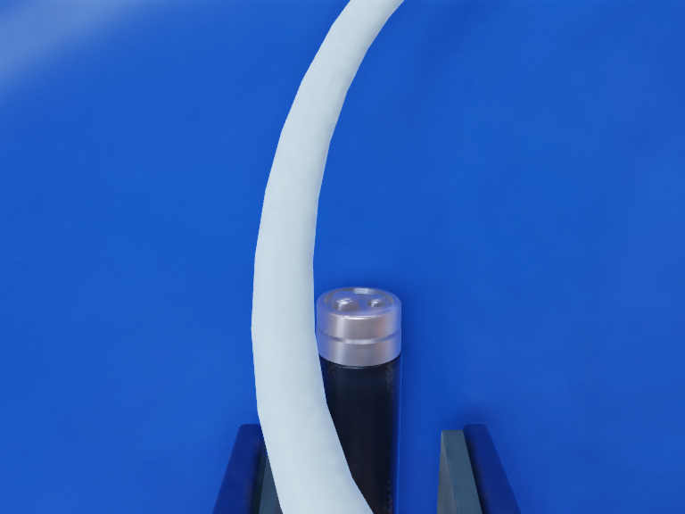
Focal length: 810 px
* **range the white cable at (310, 463) to the point at (316, 410) (millimeters):** 4
* **3D distance between the point at (380, 315) and the point at (457, 468) (millimeters):** 23
* **closest to lens, the white cable at (310, 463) or the point at (457, 468):** white cable at (310, 463)
